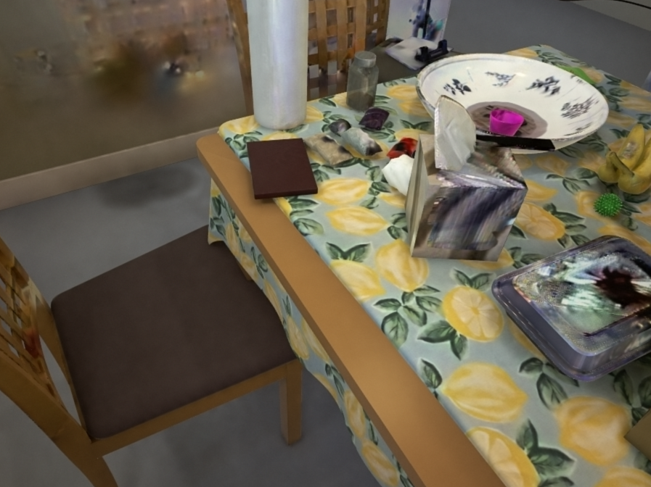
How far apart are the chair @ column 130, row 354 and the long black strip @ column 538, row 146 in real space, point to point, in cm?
76.7

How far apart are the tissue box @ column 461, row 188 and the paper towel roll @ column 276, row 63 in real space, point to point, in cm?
40.5

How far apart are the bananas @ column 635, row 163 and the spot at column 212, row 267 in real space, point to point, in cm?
82.8

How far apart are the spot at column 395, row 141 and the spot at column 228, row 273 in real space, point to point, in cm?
45.1

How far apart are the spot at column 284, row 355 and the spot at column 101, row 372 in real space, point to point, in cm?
33.0

